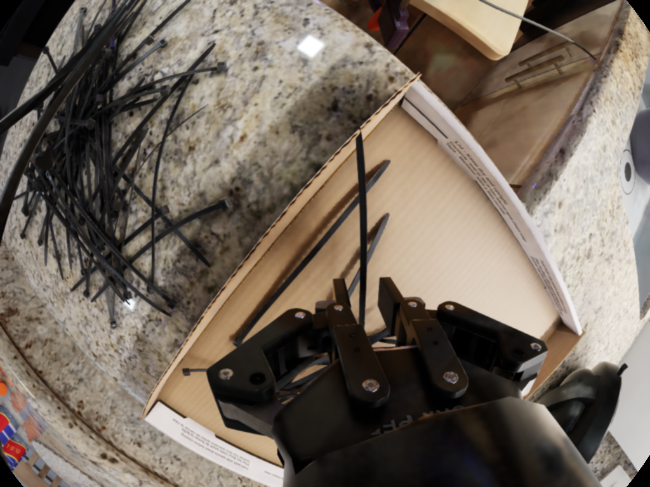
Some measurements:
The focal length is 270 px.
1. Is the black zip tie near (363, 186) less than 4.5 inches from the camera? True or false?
false
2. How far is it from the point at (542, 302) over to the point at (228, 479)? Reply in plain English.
The distance from the point at (542, 302) to the point at (228, 479) is 17.7 inches.
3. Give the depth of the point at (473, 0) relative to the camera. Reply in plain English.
The point at (473, 0) has a depth from the camera of 8.3 inches.
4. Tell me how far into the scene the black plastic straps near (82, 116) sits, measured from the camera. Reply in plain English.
Seen from the camera, the black plastic straps near (82, 116) lies at a depth of 5.5 inches.
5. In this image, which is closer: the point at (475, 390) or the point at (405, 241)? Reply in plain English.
Of the point at (475, 390) and the point at (405, 241), nearest the camera position is the point at (475, 390).
